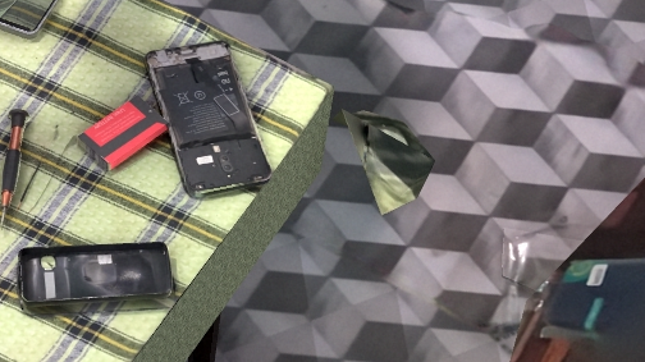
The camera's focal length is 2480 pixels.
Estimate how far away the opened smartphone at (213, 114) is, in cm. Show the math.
Physical size ≈ 7.9 cm
Opposite edges: (167, 131), (248, 103)
Size in the image = √((248 - 167)² + (131 - 103)²) = 86 px
Distance = focal length · physical size / size in the image = 2480 · 7.9 / 86 = 227.8 cm
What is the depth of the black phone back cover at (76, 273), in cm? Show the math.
Physical size ≈ 12.6 cm
Opposite edges: (20, 277), (171, 267)
Size in the image = √((171 - 20)² + (277 - 267)²) = 151 px
Distance = focal length · physical size / size in the image = 2480 · 12.6 / 151 = 206.9 cm
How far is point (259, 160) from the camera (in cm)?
214.8
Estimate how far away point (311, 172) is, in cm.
227.5
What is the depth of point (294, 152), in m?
2.190
